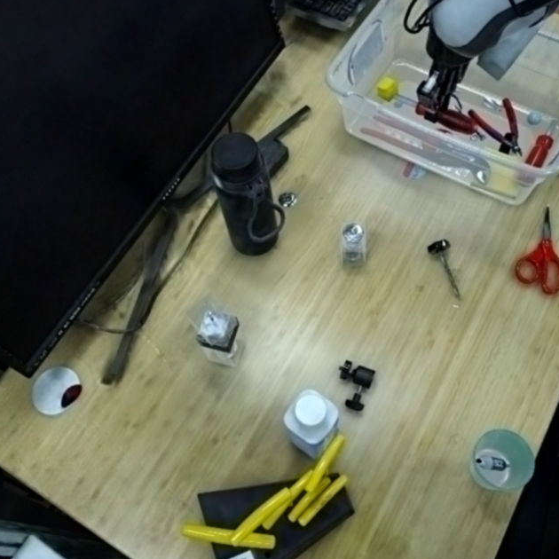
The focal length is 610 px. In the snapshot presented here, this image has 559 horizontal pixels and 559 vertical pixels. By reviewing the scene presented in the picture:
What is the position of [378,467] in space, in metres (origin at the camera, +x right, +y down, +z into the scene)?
(0.138, 0.262, 0.850)

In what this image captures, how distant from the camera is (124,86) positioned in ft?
2.773

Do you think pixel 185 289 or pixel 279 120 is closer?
pixel 185 289

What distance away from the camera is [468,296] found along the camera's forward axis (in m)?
0.950

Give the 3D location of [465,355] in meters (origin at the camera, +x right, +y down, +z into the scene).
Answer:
(0.278, 0.113, 0.910)

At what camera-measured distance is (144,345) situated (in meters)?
0.959

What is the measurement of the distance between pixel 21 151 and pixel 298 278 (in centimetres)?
45.0

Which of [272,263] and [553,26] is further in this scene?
[553,26]

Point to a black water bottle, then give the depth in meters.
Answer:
(262, 227), 0.937 meters

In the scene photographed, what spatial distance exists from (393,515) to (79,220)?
1.948 ft

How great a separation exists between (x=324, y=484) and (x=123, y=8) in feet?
2.164

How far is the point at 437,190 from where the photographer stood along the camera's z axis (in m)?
1.039

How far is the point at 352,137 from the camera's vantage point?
110.3 cm

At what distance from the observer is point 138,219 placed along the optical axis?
0.954 meters

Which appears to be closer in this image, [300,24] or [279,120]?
[279,120]

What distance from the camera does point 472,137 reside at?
1.071m

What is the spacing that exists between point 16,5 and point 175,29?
25.6cm

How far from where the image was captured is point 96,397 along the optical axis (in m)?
0.928
